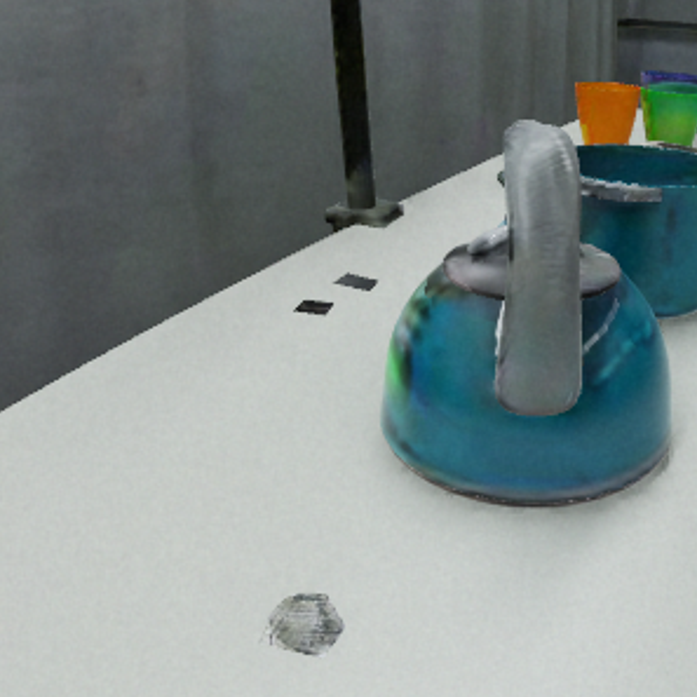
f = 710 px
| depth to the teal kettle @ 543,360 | 222mm |
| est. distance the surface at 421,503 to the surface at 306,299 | 204mm |
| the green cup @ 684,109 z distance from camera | 698mm |
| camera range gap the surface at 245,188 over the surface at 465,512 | 610mm |
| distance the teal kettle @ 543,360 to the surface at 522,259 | 34mm |
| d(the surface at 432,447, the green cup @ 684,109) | 631mm |
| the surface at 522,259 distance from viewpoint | 214mm |
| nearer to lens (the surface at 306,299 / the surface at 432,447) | the surface at 432,447 |
